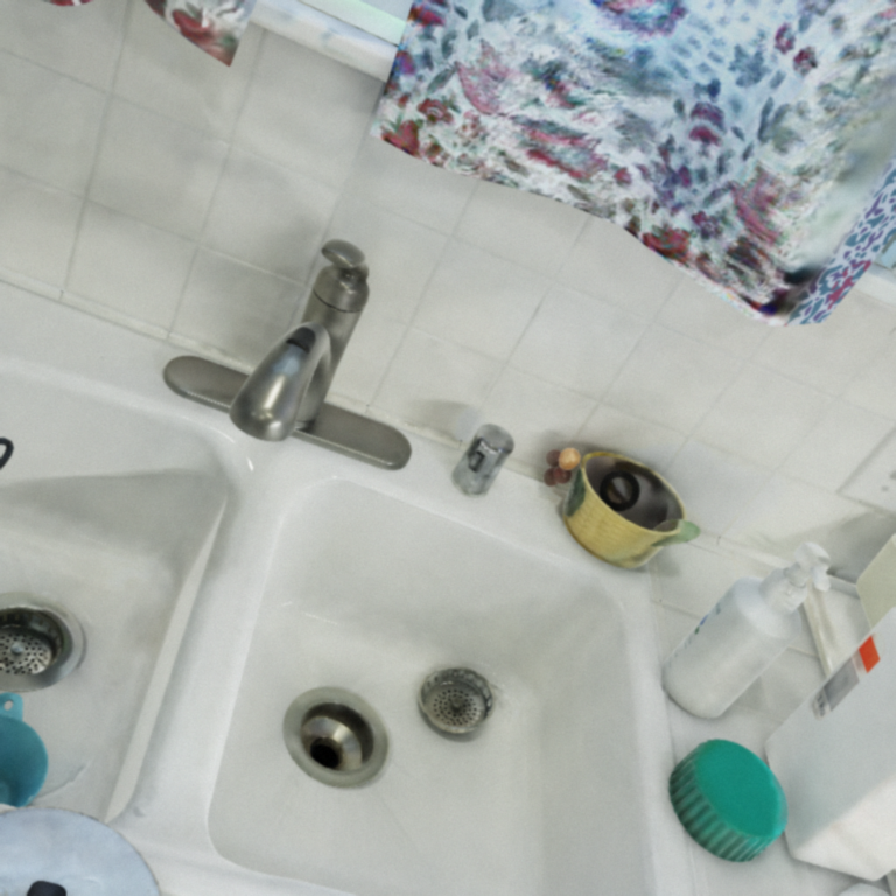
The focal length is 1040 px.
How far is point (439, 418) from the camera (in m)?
1.13
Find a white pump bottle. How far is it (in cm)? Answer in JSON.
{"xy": [699, 684], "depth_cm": 97.0}
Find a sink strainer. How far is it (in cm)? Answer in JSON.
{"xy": [457, 713], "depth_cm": 112.1}
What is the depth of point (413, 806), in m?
1.03
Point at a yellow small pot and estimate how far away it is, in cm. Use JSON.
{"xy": [622, 534], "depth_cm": 107.1}
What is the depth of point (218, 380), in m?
1.05
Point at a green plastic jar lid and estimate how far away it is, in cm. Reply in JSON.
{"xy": [740, 795], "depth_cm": 88.5}
